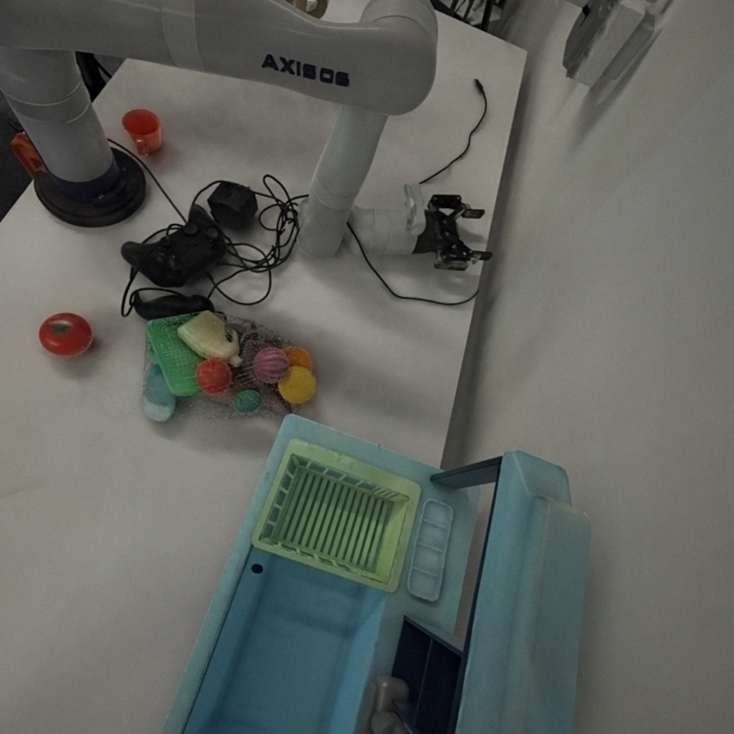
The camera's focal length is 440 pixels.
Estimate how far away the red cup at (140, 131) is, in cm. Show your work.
True span ≈ 5.8 cm
Edges: (129, 138), (159, 121)
Span in pixels = √((159 − 129)² + (138 − 121)²) = 34 px
Depth = focal length × true span ÷ span in pixels = 440 × 5.8 ÷ 34 = 75.1 cm
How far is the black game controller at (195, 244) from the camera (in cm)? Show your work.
True span ≈ 13.3 cm
Edges: (160, 287), (215, 221)
Span in pixels = √((215 − 160)² + (287 − 221)²) = 86 px
Depth = focal length × true span ÷ span in pixels = 440 × 13.3 ÷ 86 = 68.0 cm
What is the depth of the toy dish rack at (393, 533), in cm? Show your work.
True span ≈ 18.0 cm
Edges: (270, 490), (409, 538)
Span in pixels = √((409 − 270)² + (538 − 490)²) = 147 px
Depth = focal length × true span ÷ span in pixels = 440 × 18.0 ÷ 147 = 53.9 cm
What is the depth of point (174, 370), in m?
0.57
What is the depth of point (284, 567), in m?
0.59
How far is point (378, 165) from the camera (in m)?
0.87
